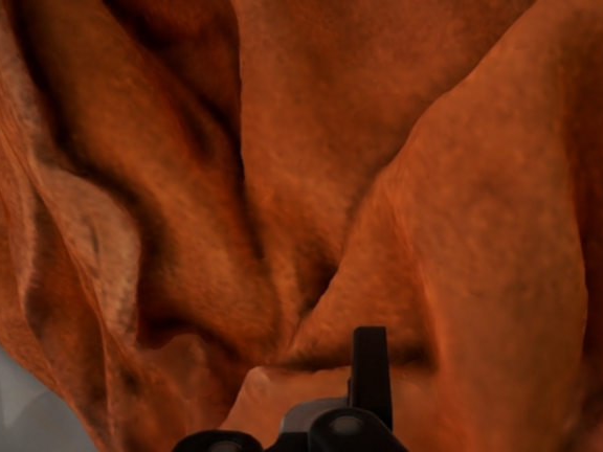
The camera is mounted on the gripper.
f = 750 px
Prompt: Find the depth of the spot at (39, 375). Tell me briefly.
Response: The depth is 354 mm.

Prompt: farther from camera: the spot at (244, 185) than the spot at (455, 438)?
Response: yep

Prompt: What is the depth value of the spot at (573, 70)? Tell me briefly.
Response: Roughly 164 mm from the viewpoint.

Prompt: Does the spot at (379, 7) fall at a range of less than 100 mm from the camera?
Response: nope

